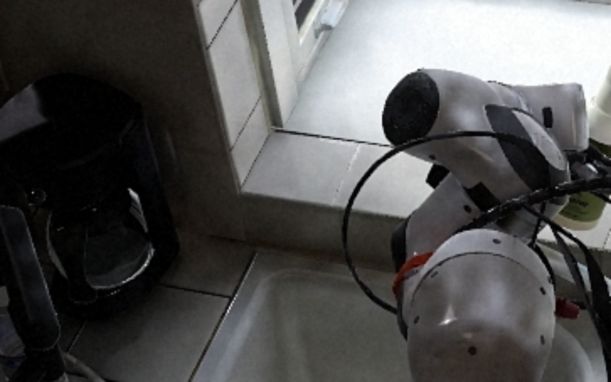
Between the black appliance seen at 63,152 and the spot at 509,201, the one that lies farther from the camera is the black appliance seen at 63,152.
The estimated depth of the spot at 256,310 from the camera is 6.7 ft.
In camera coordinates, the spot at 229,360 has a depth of 6.6 ft.
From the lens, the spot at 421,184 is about 6.7 ft away.
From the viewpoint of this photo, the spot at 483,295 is 4.1 ft away.
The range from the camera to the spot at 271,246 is 6.9 ft.
